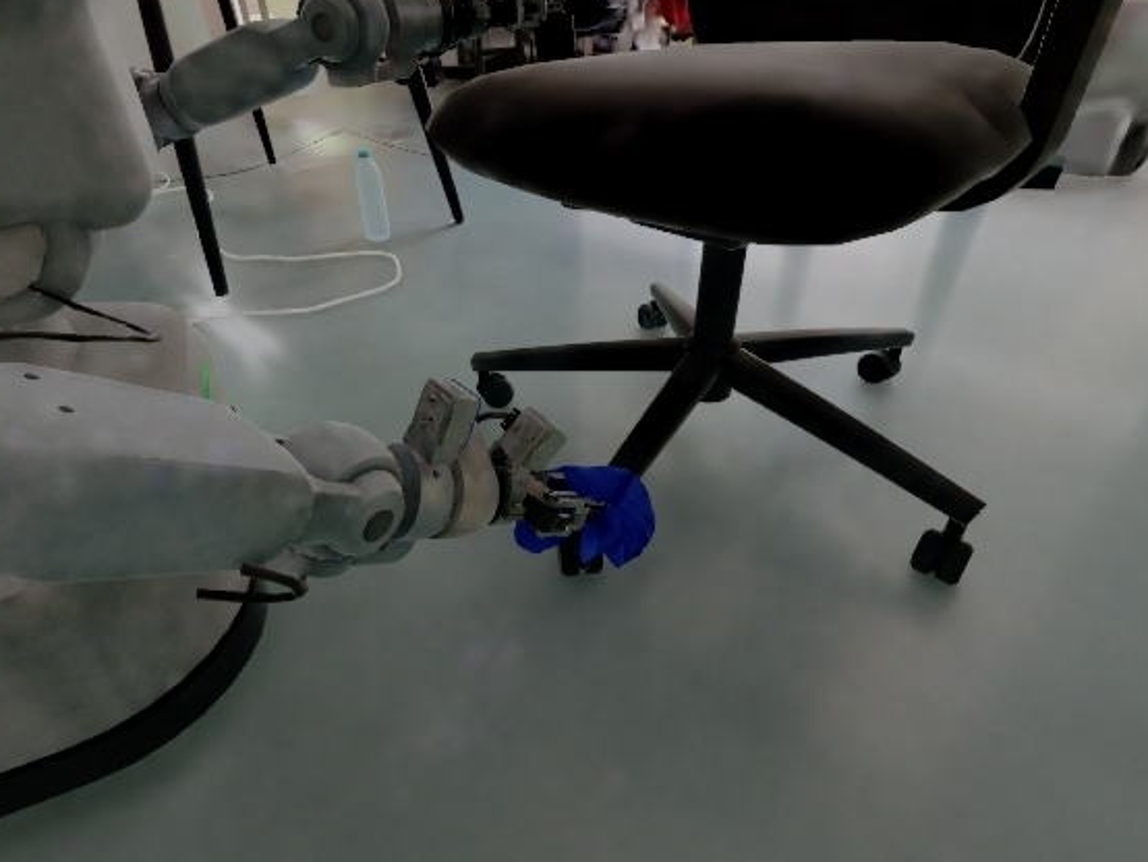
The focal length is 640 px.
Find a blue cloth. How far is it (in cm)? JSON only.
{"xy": [624, 543], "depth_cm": 63.6}
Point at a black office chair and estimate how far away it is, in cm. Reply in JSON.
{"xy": [794, 127], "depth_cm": 40.7}
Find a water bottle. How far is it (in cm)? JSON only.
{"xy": [376, 228], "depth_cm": 171.2}
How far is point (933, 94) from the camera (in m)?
0.452
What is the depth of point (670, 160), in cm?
44.8
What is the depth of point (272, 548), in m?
0.367
